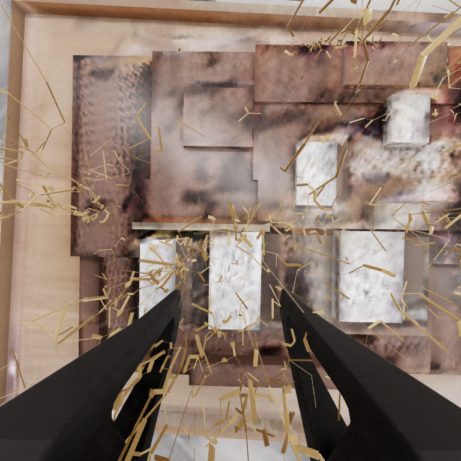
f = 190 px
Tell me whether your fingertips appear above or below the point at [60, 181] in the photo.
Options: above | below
below
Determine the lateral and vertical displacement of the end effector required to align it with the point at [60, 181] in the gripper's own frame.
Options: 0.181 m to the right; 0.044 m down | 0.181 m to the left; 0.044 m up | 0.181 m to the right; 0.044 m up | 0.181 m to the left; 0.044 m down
0.181 m to the left; 0.044 m up
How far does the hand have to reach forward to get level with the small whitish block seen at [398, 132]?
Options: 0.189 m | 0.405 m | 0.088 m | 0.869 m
0.088 m
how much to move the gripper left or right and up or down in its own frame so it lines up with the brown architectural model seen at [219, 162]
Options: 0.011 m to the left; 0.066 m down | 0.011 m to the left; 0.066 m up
0.011 m to the left; 0.066 m up
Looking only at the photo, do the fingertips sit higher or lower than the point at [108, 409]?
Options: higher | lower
higher
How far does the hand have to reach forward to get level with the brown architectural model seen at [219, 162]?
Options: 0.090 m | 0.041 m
0.090 m
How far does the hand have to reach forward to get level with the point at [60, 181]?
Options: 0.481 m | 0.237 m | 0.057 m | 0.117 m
0.117 m
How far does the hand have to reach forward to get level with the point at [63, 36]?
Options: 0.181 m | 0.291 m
0.181 m
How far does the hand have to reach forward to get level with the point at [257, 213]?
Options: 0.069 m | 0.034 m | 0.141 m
0.069 m
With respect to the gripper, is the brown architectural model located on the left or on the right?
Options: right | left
left
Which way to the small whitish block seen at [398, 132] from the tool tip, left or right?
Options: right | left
right
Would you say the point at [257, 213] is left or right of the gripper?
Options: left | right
right
